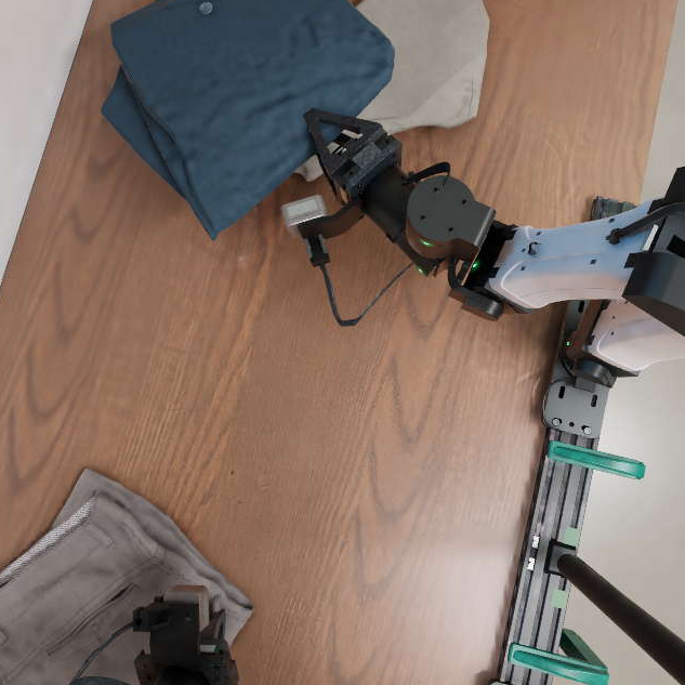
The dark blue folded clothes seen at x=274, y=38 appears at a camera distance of 0.60 m.
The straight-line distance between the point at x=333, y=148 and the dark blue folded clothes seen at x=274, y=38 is 0.20 m.
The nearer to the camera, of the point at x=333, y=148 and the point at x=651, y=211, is the point at x=651, y=211.
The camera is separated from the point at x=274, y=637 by 0.74 m.
